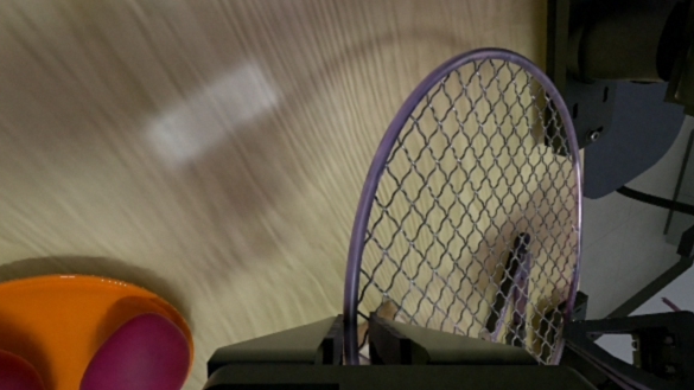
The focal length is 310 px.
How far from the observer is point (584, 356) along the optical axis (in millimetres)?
261

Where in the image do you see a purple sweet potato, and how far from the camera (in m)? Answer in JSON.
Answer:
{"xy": [114, 385], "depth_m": 0.176}

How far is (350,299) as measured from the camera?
4.80 inches

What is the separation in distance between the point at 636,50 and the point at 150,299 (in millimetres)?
378

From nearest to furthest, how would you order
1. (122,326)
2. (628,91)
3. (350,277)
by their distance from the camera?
(350,277), (122,326), (628,91)

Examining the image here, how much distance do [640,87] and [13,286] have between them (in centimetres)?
119.2

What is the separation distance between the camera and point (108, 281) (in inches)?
7.59

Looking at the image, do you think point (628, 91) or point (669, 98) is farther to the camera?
point (628, 91)

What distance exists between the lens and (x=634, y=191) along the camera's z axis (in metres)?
0.995

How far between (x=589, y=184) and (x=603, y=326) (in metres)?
0.805

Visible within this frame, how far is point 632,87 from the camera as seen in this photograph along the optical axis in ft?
2.657

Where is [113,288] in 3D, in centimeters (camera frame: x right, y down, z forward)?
(-15.3, 6.1, 20.1)

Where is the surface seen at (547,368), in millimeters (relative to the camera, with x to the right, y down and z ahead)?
(36, 32, 57)

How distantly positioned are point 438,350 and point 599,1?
31.0 centimetres

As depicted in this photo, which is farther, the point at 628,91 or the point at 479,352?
the point at 628,91

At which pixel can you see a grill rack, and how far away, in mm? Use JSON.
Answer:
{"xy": [348, 325], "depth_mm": 122}

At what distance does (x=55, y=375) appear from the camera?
0.697ft

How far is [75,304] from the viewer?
20.2 centimetres

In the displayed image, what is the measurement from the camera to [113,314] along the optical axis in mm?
214
